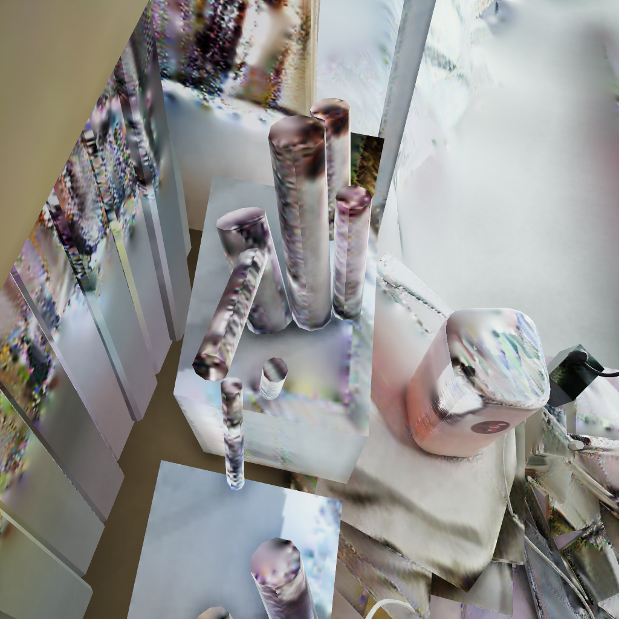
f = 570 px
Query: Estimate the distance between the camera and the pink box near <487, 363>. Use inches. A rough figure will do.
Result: 16 in
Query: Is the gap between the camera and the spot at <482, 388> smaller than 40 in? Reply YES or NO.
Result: YES
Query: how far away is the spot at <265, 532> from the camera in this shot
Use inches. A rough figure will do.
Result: 8 in
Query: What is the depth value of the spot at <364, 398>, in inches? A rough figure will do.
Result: 8 in
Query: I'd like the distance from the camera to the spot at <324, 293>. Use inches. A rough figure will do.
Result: 8 in
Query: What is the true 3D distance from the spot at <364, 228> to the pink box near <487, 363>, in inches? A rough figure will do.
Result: 10 in
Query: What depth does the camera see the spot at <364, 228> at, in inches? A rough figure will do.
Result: 7 in
